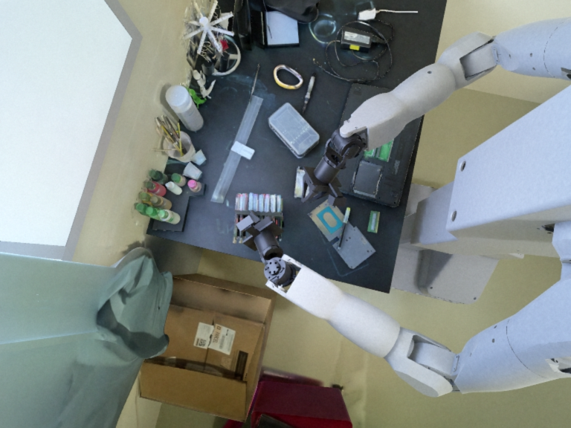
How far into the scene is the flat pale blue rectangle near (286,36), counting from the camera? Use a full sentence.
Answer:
From the viewpoint of this photo, the flat pale blue rectangle near (286,36) is 123.5 cm away.
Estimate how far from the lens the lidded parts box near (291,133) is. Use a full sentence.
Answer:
Relative to the camera, the lidded parts box near (291,133) sits at a depth of 115.3 cm.
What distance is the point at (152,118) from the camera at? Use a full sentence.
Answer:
From where the picture was taken, the point at (152,118) is about 104.8 cm away.
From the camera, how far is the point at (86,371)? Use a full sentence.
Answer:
In camera coordinates, the point at (86,371) has a depth of 92.3 cm.
